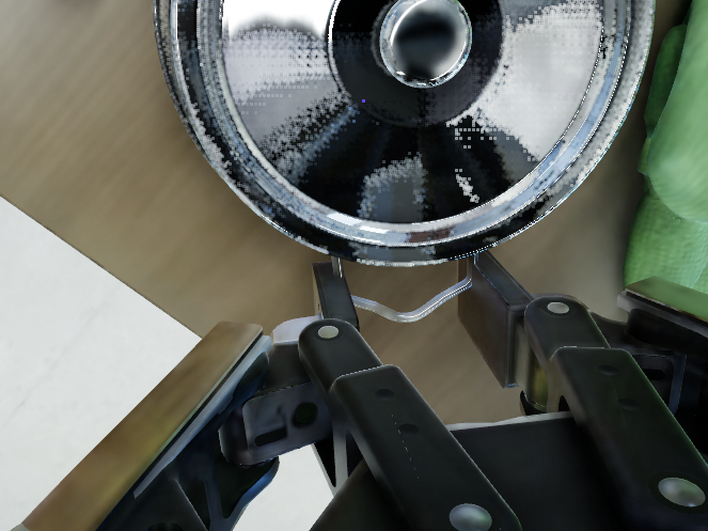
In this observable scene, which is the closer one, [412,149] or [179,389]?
[179,389]

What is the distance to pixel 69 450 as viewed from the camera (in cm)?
103.0

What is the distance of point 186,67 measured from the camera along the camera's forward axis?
12.6cm

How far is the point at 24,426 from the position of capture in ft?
3.28

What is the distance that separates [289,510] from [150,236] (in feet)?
3.49

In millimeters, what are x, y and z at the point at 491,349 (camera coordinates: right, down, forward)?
(32, 20, 153)

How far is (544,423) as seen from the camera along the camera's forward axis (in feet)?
0.33

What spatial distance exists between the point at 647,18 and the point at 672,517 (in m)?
0.10

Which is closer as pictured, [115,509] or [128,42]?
[115,509]

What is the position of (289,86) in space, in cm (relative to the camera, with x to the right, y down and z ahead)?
(-1.3, -3.7, 13.1)

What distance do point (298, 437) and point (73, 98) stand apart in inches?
4.18

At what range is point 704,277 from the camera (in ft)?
0.68

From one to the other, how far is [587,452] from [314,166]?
3.09 inches

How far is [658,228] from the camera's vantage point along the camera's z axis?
7.43 inches

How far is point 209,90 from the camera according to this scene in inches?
5.06

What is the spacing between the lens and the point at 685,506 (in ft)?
0.25

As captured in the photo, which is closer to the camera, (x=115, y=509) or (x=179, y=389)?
(x=115, y=509)

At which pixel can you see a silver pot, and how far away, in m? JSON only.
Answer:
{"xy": [159, 13], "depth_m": 0.123}
